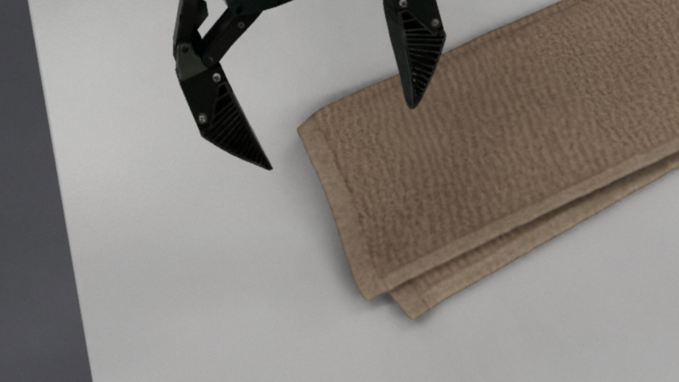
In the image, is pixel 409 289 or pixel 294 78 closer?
pixel 409 289

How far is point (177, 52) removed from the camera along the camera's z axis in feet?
1.43

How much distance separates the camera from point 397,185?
2.013ft

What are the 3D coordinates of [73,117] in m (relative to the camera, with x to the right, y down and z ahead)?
(-0.213, -0.059, 0.645)

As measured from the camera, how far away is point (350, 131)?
0.61 m

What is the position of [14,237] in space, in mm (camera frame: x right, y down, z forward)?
(-570, 82, 1417)

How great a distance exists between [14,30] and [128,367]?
1.12 meters

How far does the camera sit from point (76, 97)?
650mm

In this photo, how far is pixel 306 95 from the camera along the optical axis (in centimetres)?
64.8

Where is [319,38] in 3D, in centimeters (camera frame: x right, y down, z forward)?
(-1.6, -12.7, 66.1)

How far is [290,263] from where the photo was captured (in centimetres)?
61.2

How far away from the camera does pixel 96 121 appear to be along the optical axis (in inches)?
25.36

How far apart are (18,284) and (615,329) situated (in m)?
1.11

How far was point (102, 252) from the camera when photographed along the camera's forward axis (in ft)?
2.02

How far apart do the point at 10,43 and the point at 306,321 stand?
1.15 metres

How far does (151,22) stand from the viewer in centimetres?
66.7

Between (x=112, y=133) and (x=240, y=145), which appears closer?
(x=240, y=145)

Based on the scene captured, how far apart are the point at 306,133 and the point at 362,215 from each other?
77mm

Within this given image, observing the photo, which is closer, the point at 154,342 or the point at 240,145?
the point at 240,145

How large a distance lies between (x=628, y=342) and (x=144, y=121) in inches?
16.20

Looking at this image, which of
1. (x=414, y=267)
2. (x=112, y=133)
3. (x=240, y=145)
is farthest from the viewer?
(x=112, y=133)

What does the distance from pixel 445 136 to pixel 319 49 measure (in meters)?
0.13

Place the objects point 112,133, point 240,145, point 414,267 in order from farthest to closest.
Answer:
point 112,133 → point 414,267 → point 240,145
